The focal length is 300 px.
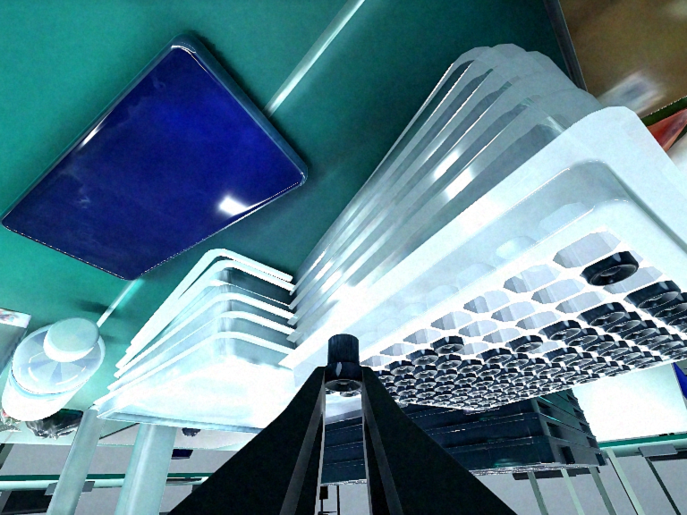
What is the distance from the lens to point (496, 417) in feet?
0.958

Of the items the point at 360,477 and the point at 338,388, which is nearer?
the point at 338,388

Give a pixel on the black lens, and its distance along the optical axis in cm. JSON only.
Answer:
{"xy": [657, 334], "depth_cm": 14.7}

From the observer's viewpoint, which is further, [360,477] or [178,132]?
[360,477]

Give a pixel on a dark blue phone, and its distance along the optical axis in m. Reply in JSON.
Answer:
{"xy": [181, 148], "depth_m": 0.144}

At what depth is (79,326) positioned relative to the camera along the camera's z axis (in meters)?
0.250

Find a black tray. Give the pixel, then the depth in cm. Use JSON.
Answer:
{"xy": [532, 449], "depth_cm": 26.6}

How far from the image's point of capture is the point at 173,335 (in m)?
0.235

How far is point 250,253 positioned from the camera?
0.226 m

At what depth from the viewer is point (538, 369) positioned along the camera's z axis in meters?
0.185

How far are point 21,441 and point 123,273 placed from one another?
975 mm

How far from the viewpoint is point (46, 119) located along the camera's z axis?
5.54 inches

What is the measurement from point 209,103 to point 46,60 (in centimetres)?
6.6

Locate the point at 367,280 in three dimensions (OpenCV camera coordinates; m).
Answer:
(0.012, 0.012, 0.156)

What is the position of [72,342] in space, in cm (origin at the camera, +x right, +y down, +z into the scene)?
(-21.9, 6.9, 24.3)

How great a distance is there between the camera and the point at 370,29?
12.0cm

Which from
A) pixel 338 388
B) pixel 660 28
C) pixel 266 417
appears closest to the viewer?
pixel 338 388

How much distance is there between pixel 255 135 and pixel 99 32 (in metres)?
0.066

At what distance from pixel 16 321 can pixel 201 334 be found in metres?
0.230

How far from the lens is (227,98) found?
12.7 cm
